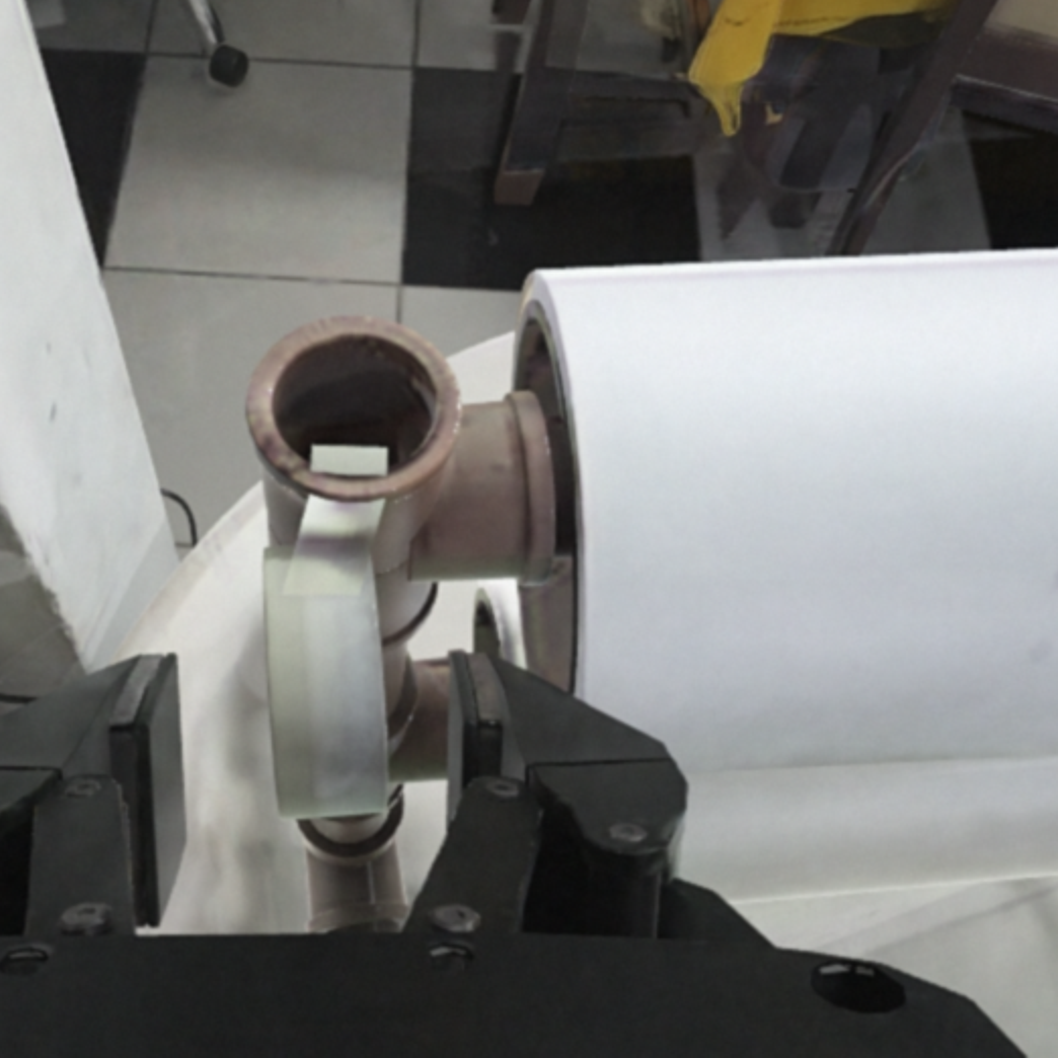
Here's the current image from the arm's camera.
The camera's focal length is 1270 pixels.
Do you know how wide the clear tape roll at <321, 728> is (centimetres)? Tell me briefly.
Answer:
About 1.6 centimetres.
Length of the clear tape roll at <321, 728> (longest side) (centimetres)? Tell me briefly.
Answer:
It comes to about 4.6 centimetres.
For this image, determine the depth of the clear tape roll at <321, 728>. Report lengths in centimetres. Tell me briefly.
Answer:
17.7 centimetres.
